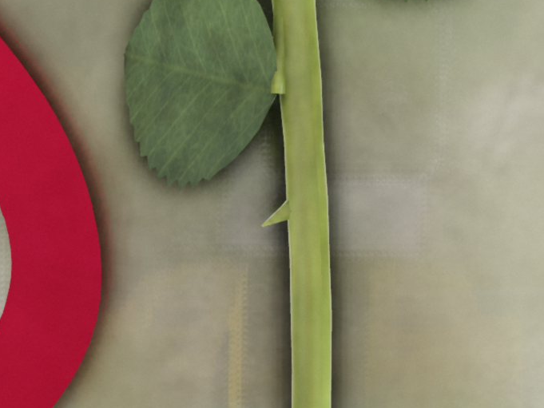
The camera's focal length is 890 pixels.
In the actual world, the spot at pixel 476,248 is how far from the rose at 181,61?
Answer: 40 millimetres.
Please verify whether the lens is less than 70 millimetres from the rose at 181,61. True or false?
Answer: False.
At what distance from the camera does the spot at pixel 476,248 appear?
Answer: 105 millimetres.
How much distance separates the camera from the spot at pixel 20,342?
Answer: 108 millimetres.
What is the distance between the camera and the spot at pixel 115,21?
Answer: 104 millimetres.
